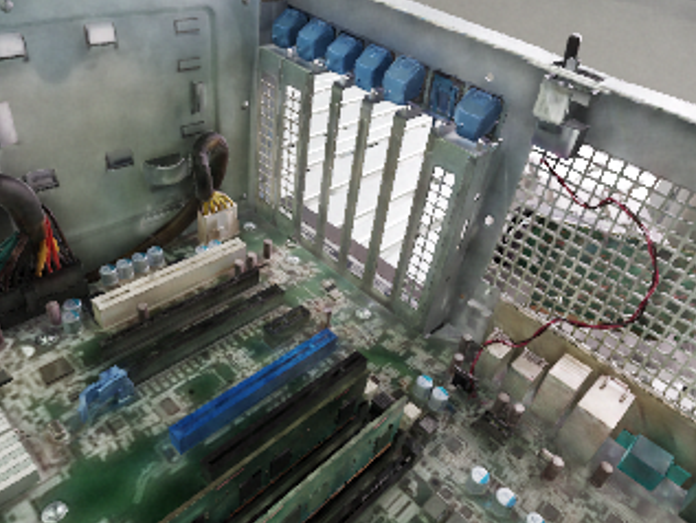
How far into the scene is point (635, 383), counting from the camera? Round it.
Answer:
That's 23 centimeters.
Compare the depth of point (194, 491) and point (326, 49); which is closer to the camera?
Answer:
Point (194, 491), by the look of it.
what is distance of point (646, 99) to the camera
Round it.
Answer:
Its depth is about 18 centimeters.
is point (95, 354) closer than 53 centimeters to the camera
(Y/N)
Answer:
Y
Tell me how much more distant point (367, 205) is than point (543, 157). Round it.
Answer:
Depth difference is 21 centimeters.
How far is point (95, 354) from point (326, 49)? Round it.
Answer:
Roughly 19 centimeters in a straight line.
